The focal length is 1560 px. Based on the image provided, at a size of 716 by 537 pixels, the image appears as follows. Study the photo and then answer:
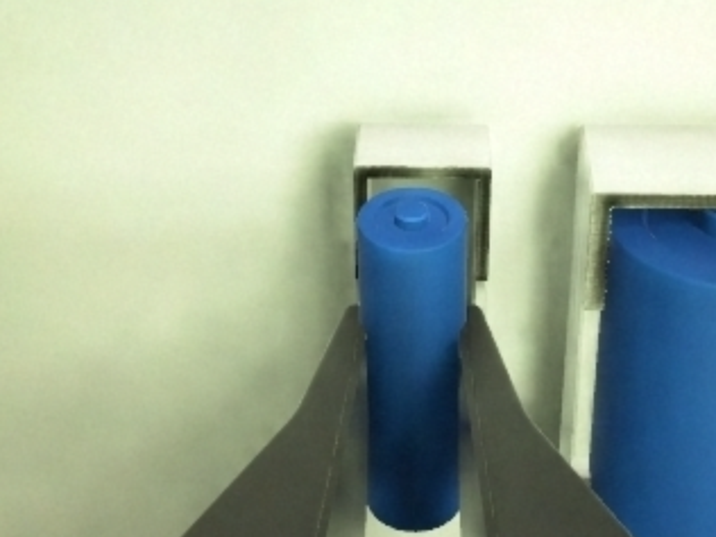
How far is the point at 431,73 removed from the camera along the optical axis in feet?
0.710

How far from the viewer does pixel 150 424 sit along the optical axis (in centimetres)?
25.1

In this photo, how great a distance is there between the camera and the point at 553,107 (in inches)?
8.59

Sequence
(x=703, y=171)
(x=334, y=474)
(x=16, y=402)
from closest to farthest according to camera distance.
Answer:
(x=334, y=474) → (x=703, y=171) → (x=16, y=402)

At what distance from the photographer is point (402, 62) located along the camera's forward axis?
0.216 meters

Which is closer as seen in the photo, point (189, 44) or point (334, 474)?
point (334, 474)

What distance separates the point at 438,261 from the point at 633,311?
0.093 ft

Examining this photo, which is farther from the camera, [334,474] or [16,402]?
[16,402]

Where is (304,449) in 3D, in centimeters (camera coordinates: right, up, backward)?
(-0.6, -2.1, -18.1)

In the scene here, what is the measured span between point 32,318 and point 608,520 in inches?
4.27

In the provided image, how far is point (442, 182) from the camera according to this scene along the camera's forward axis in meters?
0.225

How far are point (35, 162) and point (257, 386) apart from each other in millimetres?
50

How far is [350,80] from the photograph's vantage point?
218 millimetres

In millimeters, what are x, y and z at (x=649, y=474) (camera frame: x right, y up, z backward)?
(40, -28, -214)

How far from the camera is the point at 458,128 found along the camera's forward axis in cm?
21.9

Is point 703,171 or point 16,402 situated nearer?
point 703,171

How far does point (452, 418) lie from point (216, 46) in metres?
0.061

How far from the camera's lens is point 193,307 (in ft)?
0.784

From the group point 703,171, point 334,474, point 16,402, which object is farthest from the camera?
point 16,402

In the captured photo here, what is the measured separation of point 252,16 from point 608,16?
0.049 metres

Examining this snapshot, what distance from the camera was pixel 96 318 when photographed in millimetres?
241

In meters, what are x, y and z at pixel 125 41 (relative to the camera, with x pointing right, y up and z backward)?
(-0.032, 0.031, -0.216)
